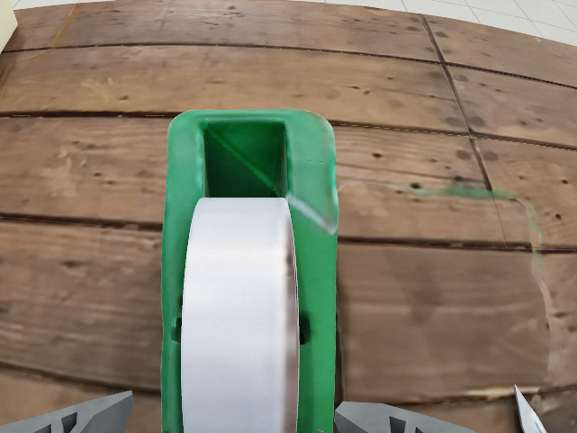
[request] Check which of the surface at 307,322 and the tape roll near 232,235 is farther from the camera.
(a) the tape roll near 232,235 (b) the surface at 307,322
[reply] b
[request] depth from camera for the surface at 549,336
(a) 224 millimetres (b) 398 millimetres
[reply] a
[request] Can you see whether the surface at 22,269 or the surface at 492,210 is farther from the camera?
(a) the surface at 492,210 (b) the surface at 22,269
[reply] a
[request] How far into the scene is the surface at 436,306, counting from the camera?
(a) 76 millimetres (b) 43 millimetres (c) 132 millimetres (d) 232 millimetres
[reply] d
